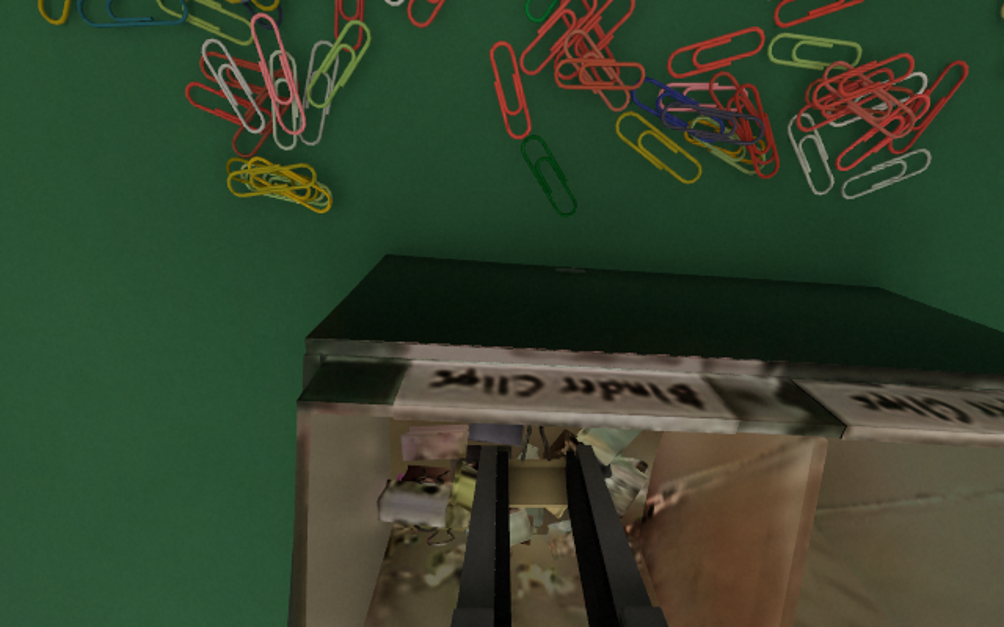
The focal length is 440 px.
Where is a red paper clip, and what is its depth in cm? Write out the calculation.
Position in the image: (756, 28)
Endpoints: (667, 67), (765, 38)
Apparent span = sqrt((765 - 667)^2 + (67 - 38)^2) = 102 px
Real span ≈ 2.9 cm
Distance = focal length * real span / apparent span = 440 * 2.9 / 102 = 12.5 cm
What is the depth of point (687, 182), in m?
0.142
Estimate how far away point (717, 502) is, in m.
0.108
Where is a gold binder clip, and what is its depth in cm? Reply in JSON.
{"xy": [532, 486], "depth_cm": 11.6}
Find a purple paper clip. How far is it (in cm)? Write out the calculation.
Position in the image: (694, 130)
Endpoints: (660, 114), (763, 133)
Apparent span = sqrt((763 - 660)^2 + (133 - 114)^2) = 105 px
Real span ≈ 3.1 cm
Distance = focal length * real span / apparent span = 440 * 3.1 / 105 = 13.0 cm
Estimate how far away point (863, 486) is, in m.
0.151
